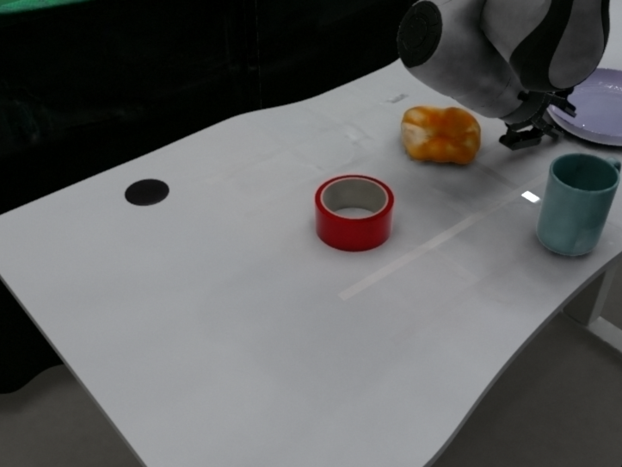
the teal mug at (x=581, y=197) grip opening: 75mm.
the teal mug at (x=581, y=197) max extent: 119mm.
breadth of the red tape at (x=347, y=188): 93mm.
